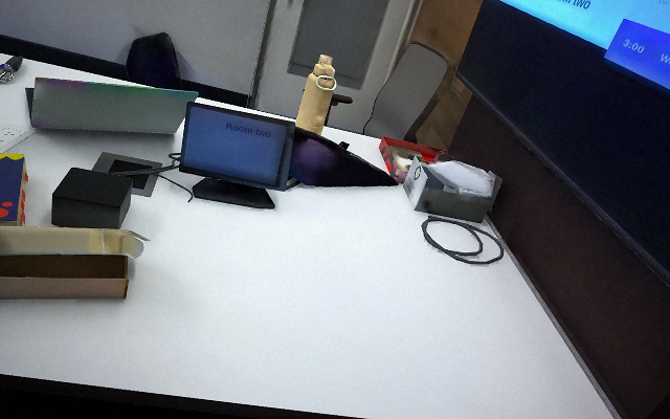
measured depth of the chair near <410, 136> (m)	2.04
measured depth of the small monitor near <210, 145> (m)	1.18
measured depth of the grey open box near <423, 194> (m)	1.43
measured depth of the cardboard box near <104, 259> (m)	0.93
measured depth of the black small box near <106, 206> (m)	0.96
measured depth of the black bag near <312, 160> (m)	1.38
camera range to the yellow water bottle near <318, 90> (m)	1.59
